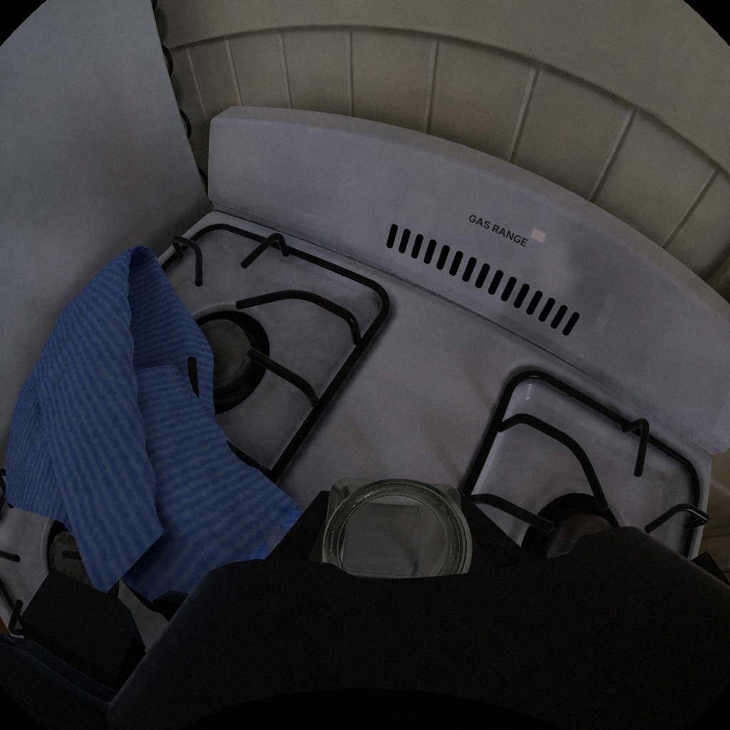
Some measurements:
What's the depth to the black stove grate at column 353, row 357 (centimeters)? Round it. 24 centimeters
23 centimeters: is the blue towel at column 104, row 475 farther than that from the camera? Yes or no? No
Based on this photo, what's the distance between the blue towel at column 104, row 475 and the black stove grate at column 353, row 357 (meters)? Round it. 0.17 meters
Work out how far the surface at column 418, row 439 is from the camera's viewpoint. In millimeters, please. 211 millimeters
